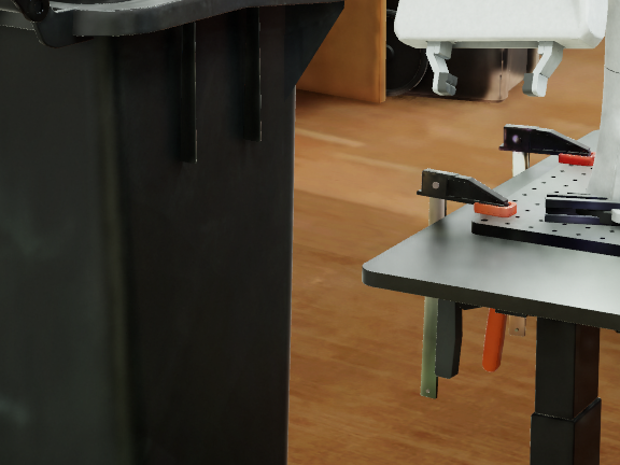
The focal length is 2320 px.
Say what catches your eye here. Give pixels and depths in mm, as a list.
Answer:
- clamp [440,351]: 2421 mm

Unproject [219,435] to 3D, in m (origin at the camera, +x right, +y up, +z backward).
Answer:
(-0.111, -0.248, -2.835)

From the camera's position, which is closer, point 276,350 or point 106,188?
point 106,188

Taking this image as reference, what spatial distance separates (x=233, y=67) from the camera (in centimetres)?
272.7

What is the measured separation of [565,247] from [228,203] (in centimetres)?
59.7

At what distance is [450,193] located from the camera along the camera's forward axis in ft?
7.803

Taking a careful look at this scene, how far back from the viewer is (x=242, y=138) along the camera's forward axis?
2.768m

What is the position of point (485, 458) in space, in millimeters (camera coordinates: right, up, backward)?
(294, -377, -3873)

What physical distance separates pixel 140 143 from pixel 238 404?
41.0 cm

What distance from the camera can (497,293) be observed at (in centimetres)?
215.8

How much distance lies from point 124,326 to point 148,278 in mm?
62

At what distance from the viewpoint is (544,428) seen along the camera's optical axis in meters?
2.465

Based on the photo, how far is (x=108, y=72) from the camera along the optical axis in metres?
2.553

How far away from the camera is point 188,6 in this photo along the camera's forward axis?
256.4 cm

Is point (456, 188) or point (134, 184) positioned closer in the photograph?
point (456, 188)

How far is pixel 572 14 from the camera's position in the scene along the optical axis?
2.026 metres

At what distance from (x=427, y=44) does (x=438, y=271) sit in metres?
0.235

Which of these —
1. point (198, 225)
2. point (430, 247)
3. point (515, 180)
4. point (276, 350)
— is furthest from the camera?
point (276, 350)
